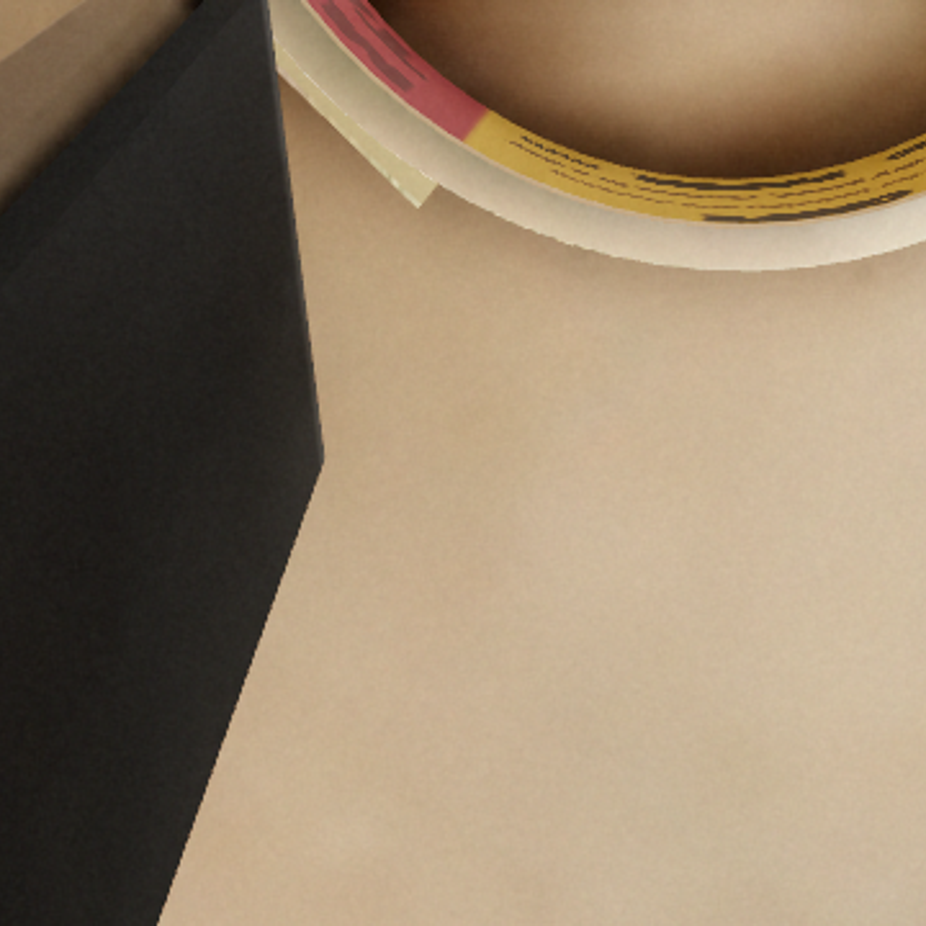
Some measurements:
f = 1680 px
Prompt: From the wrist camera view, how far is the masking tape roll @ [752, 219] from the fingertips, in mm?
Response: 37 millimeters

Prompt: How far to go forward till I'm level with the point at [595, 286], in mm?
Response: 53 millimeters

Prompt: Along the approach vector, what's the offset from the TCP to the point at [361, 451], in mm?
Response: 50 millimeters

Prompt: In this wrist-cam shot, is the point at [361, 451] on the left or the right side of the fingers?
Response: left

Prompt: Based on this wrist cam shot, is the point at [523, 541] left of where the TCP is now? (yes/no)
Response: yes

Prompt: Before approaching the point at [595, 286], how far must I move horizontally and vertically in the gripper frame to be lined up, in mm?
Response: left 8 millimeters and down 27 millimeters

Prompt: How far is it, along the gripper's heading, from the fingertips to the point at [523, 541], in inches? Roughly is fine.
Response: 2 inches

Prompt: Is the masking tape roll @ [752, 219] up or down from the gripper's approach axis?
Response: down

